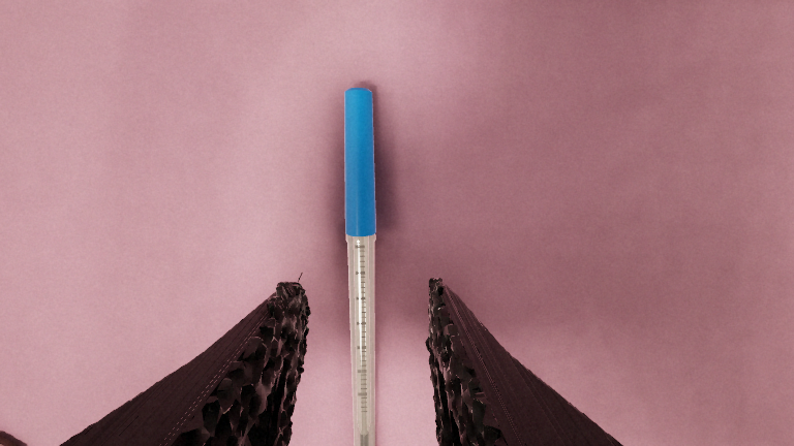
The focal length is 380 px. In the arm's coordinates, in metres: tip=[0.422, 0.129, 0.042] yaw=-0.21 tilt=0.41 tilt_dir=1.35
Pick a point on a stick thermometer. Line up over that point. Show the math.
Stick thermometer: pixel (361, 310)
Where the gripper would land: (369, 283)
Offset right in the picture ≈ -0.002 m
Offset up in the picture ≈ -0.008 m
Picture right, in the arm's axes = (cos(yaw), sin(yaw)) = (cos(-0.21), sin(-0.21)) = (0.978, -0.208)
Picture up, in the arm's axes = (-sin(yaw), cos(yaw)) = (0.208, 0.978)
Move = offset right * picture right + offset up * picture up = -0.002 * (0.978, -0.208) + (-0.008) * (0.208, 0.978) = (-0.004, -0.007) m
Goal = tip + move = (0.422, 0.129) + (-0.004, -0.007) = (0.418, 0.122) m
Length of the move = sqrt((-0.004)^2 + (-0.007)^2) = 0.008 m
Lined up before the move (within 0.02 m)? 0.008 < 0.02, so yes
